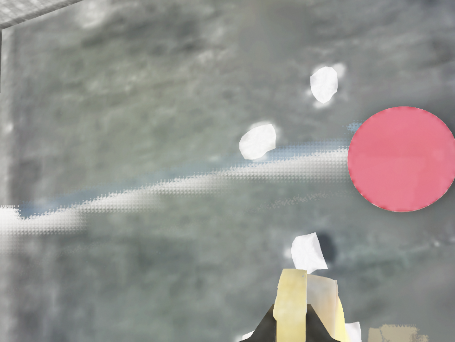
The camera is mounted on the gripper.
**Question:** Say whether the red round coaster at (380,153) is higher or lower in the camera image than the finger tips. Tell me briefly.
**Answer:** The red round coaster at (380,153) is higher in the camera image.

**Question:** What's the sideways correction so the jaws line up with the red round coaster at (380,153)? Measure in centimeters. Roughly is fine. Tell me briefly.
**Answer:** Just about 7cm right.

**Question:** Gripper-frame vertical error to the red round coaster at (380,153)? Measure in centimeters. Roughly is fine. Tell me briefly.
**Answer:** Move 4cm down.

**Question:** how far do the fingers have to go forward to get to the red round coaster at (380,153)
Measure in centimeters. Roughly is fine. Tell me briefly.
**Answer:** 29cm forward.

